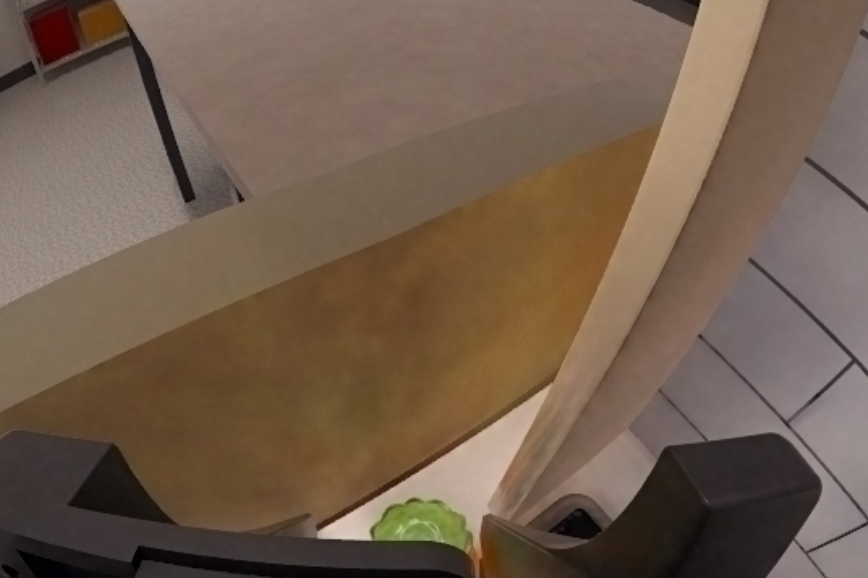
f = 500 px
What up/down adjustment of the end effector, in its own frame, centers it on the spot at column 425, row 59, in cm?
Answer:
up by 15.8
How far in the gripper's pointing direction does the spot at column 543, row 292 lie beyond the fingertips, in cm? Digits only.
Answer:
3.6
Distance of the spot at column 248, row 131 from the lens, in cm? Digits only.
Answer:
36.5
